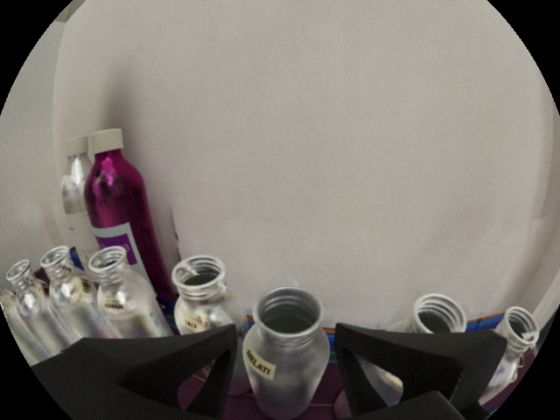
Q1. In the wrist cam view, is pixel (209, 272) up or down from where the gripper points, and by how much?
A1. 0.022 m up.

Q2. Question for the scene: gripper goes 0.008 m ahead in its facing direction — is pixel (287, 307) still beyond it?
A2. yes

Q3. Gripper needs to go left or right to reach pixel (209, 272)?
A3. Left, as far as I can tell.

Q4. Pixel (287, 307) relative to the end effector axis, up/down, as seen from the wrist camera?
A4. Nudge it 0.008 m up.

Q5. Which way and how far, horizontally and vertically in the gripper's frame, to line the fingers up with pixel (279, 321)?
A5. Go 0.003 m left and 0.013 m down.

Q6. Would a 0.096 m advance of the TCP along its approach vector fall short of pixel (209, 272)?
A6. no

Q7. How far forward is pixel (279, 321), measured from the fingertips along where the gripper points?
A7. It's 0.039 m.

